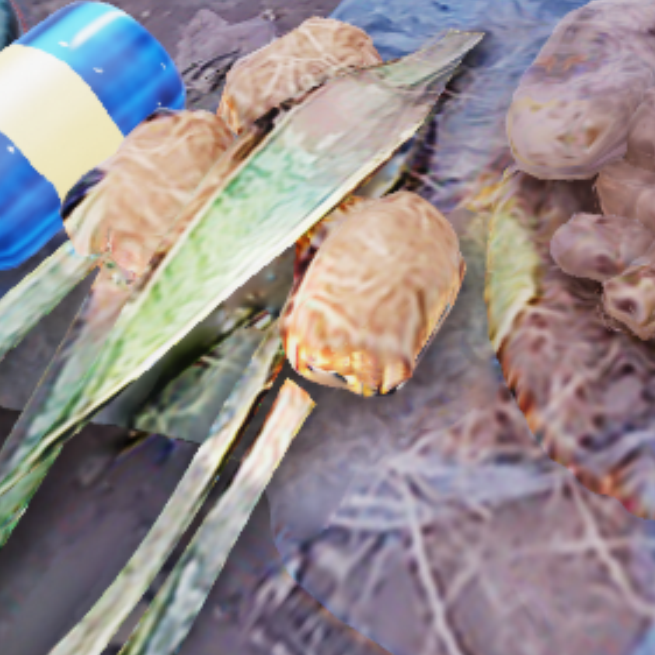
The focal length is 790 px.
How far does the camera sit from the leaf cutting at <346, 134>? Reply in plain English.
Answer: I'd say 29.2 cm.
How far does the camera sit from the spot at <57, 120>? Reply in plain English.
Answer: I'd say 32.0 cm.
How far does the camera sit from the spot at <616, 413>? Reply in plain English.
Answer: I'd say 22.5 cm.
